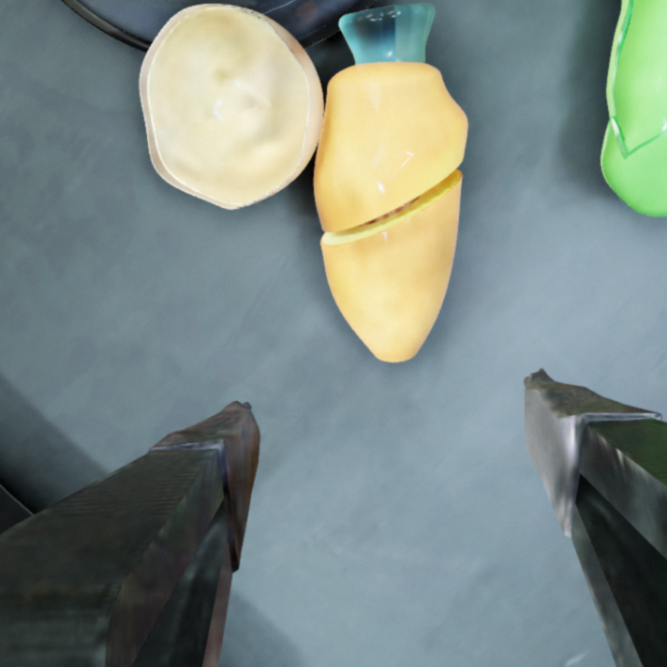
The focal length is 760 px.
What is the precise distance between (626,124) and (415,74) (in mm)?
51

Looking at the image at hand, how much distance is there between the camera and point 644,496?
0.315 feet

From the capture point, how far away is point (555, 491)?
13.1cm

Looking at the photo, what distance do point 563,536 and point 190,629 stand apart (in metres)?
0.140

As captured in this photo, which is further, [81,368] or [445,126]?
[81,368]

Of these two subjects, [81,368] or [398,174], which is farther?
[81,368]

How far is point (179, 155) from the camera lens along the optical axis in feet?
0.622

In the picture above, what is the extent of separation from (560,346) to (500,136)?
5.9 cm

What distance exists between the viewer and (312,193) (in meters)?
0.202

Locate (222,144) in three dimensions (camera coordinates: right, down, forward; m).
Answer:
(-0.029, -0.049, 0.197)

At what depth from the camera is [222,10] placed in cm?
17.0

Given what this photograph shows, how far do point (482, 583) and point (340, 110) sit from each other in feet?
0.463

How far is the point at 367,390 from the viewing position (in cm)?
21.3

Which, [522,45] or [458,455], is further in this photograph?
[458,455]

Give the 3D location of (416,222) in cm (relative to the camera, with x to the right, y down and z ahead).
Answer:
(1.8, -2.5, 16.9)

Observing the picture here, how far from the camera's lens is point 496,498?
0.718ft

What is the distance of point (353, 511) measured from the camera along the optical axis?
22.0 centimetres
